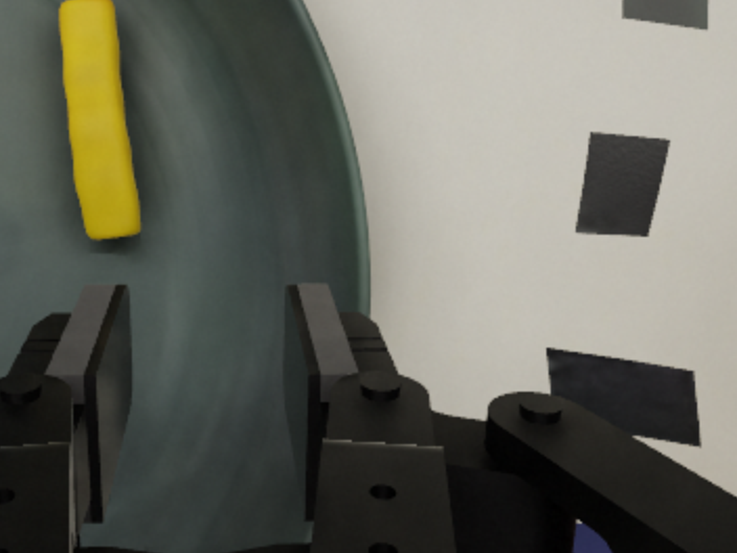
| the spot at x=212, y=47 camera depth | 21.6 centimeters |
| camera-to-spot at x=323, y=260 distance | 20.2 centimeters |
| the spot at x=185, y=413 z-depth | 21.9 centimeters |
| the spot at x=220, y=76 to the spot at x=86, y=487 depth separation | 9.2 centimeters |
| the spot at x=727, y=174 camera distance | 24.5 centimeters |
